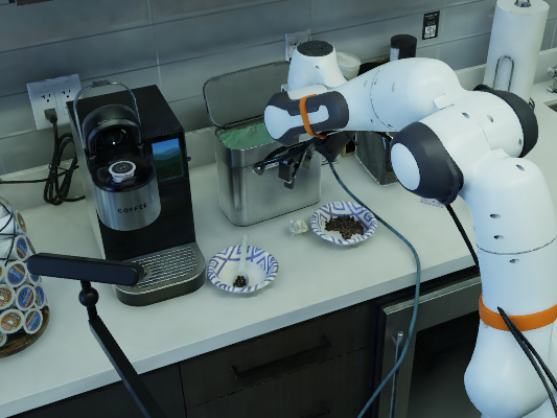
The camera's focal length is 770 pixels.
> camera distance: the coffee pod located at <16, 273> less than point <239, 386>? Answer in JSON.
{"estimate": true}
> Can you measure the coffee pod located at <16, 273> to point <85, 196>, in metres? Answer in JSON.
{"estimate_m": 0.44}
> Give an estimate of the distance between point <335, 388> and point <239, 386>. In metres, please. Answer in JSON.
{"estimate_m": 0.27}
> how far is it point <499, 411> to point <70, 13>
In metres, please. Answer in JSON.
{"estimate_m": 1.22}
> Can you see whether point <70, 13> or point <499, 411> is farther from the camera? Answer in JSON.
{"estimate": "point <70, 13>"}
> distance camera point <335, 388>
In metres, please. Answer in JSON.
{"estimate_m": 1.80}
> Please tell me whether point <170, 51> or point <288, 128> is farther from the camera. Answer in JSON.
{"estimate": "point <170, 51>"}
